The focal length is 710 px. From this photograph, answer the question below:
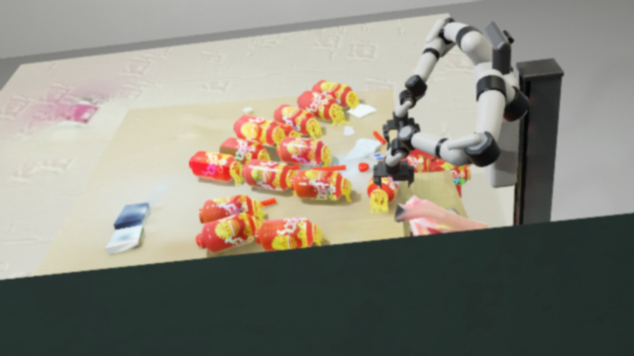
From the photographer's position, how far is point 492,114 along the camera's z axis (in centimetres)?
202.9

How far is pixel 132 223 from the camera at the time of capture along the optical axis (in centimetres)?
264.1

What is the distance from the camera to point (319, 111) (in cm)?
309.5

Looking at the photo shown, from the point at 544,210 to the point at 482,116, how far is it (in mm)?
688

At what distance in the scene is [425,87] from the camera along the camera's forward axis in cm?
251.0

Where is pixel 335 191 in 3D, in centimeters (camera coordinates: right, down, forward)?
(6.7, 4.9, 258.2)

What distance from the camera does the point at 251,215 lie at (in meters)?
2.54

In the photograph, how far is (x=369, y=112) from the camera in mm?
3155

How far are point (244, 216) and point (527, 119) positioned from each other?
1013mm

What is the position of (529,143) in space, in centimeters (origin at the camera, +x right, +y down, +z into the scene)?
(72.2, -11.6, 239.7)

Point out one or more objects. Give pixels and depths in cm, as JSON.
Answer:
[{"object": "red lantern", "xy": [225, 169], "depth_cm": 277.0}]

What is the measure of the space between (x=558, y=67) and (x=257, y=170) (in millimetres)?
1142

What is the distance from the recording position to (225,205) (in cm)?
252.2

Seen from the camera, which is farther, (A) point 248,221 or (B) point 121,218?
(B) point 121,218

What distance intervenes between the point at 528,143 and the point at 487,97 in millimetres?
415

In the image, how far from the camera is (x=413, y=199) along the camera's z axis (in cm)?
226.7

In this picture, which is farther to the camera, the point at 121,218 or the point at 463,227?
the point at 121,218

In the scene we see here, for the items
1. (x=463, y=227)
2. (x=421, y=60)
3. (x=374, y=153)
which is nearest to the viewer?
(x=463, y=227)
